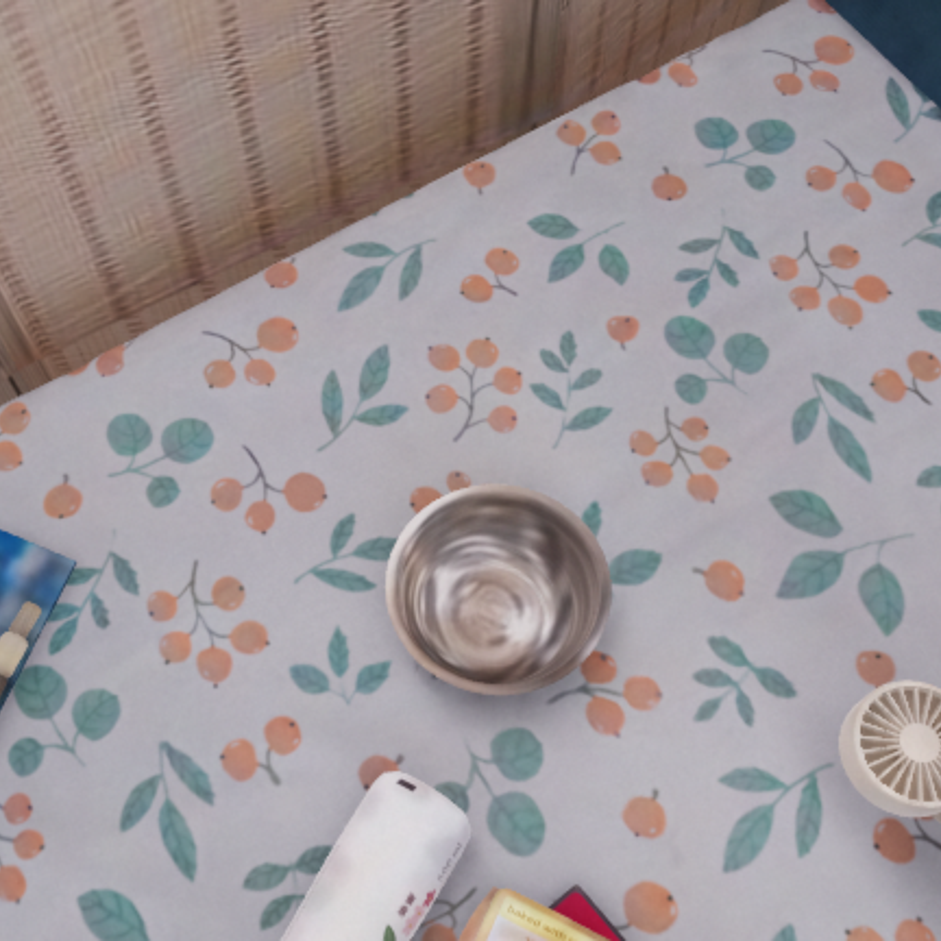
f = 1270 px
breadth of the silver metal bowl:
130 millimeters
the white handheld fan depth:
607 millimeters
the white bottle distance to camera:
664 millimeters
